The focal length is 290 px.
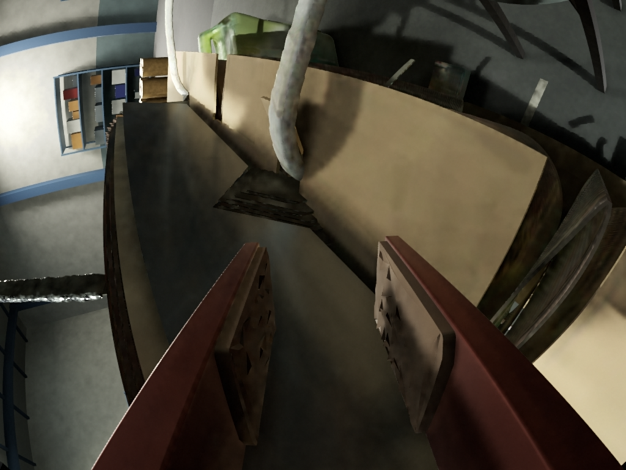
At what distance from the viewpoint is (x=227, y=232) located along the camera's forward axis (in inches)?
5.03

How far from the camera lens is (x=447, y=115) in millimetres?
77

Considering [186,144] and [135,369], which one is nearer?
[135,369]

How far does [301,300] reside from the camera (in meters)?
0.104

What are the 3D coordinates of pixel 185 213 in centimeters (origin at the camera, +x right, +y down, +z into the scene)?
(-6.2, -1.0, 13.5)

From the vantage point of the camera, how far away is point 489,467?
0.021 meters

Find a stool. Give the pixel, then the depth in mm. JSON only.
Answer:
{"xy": [599, 67], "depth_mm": 229}

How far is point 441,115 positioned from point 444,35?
0.693 meters

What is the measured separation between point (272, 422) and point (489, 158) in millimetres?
94

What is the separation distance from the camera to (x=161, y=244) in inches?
4.57

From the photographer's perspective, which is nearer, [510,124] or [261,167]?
[261,167]

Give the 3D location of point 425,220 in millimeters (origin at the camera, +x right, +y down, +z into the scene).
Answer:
(37, -5, 93)

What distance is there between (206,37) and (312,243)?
2.650ft

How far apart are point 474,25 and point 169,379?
0.759 m

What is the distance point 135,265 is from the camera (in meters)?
0.110

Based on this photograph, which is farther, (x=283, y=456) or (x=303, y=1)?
(x=303, y=1)

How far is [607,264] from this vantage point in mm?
127

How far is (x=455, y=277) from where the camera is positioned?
0.087 metres
